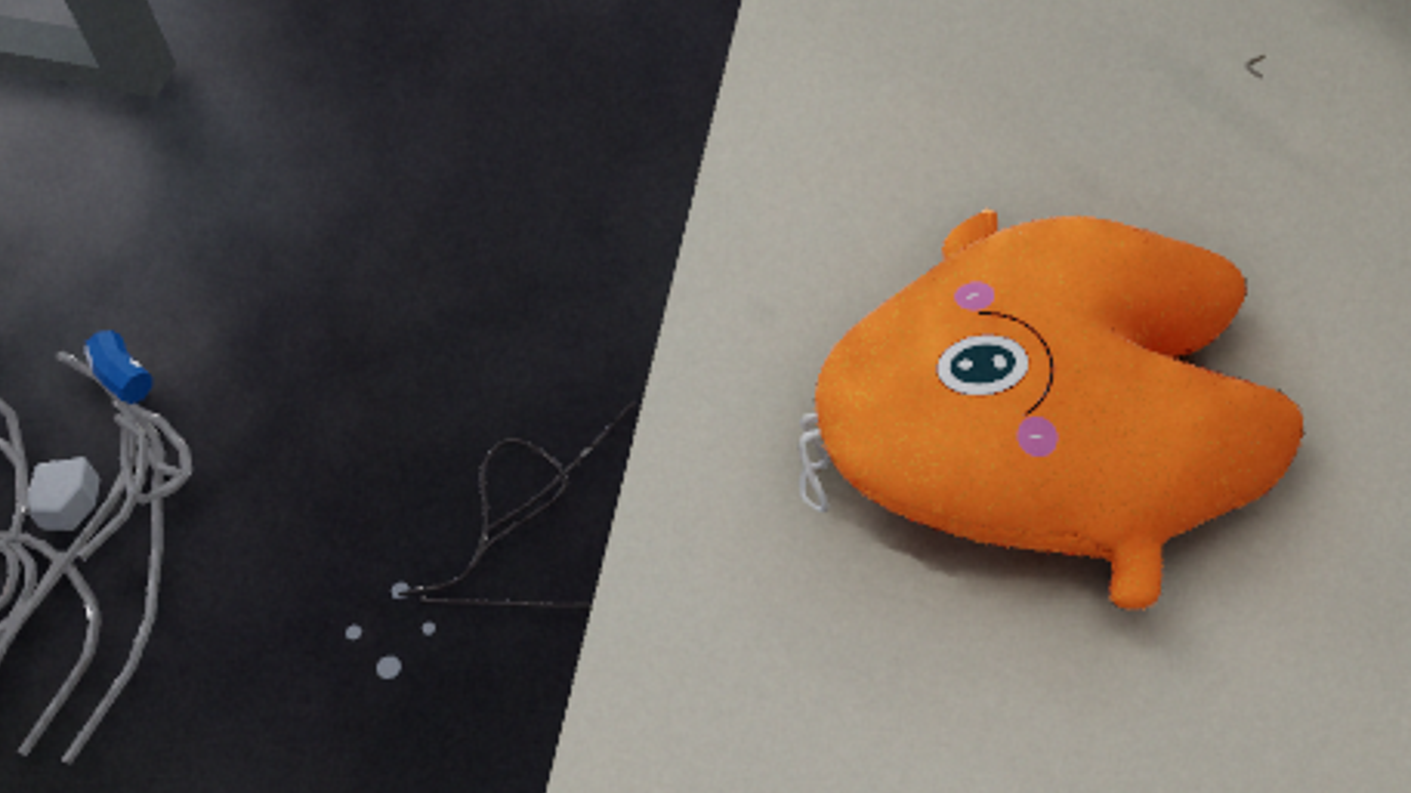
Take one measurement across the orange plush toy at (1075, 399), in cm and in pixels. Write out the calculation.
Physical size ~ 10.4 cm
Edges: (853, 327), (1287, 468)
Apparent size = sqrt((1287 - 853)**2 + (468 - 327)**2) = 456 px
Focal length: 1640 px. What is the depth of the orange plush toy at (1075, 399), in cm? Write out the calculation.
Depth = focal length * physical size / apparent size = 1640 * 10.4 / 456 = 37.4 cm
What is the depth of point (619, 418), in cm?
132.3
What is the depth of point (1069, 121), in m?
0.459
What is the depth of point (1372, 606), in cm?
37.1
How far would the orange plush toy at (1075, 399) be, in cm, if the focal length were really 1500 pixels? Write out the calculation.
Depth = focal length * physical size / apparent size = 1500 * 10.4 / 456 = 34.2 cm
